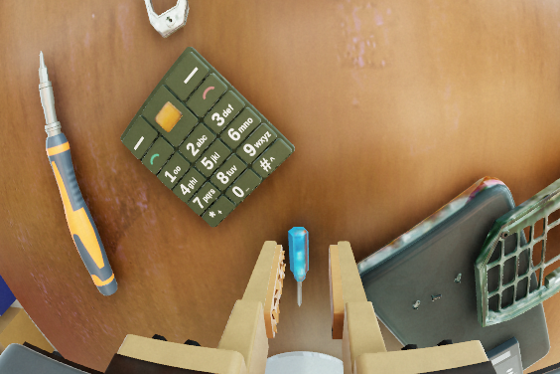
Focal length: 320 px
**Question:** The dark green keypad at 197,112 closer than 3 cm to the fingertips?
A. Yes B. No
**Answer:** B.

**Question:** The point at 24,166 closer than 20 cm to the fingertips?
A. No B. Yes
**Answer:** B.

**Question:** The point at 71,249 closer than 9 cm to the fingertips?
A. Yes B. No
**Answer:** B.

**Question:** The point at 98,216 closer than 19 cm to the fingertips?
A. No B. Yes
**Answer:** B.

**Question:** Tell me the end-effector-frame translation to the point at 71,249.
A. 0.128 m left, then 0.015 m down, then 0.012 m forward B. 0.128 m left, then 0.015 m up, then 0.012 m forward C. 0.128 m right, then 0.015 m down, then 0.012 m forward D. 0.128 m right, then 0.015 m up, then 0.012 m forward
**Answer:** A.

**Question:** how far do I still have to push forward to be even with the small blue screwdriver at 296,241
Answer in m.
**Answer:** 0.006 m

